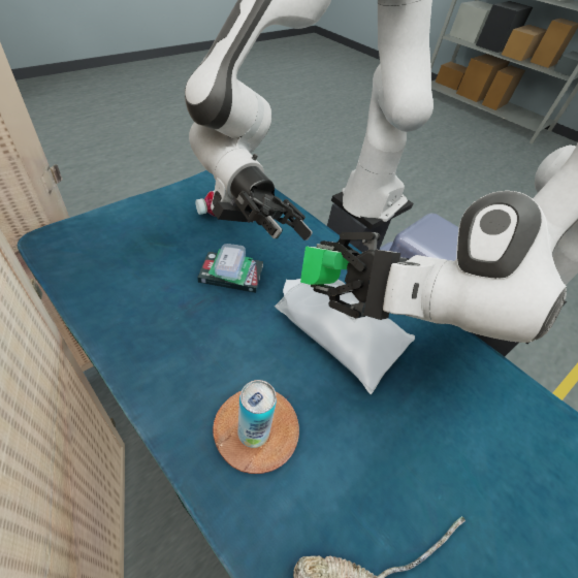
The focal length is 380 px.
<question>Depth of the clear plastic case at (227,260) from the viewer (meters)?</question>
<answer>I'd say 0.881 meters.</answer>
<question>What margin of depth does the spot at (478,357) have over the spot at (352,565) (meters)?</question>
<answer>Estimated 0.313 meters.</answer>
<question>Report the depth value at the spot at (540,307). (Unit: meters)</question>
<answer>Its depth is about 0.419 meters.</answer>
<question>Figure out whether the spot at (531,199) or the blue drink can at (256,409) is nearer the camera.</question>
<answer>The spot at (531,199) is closer to the camera.</answer>
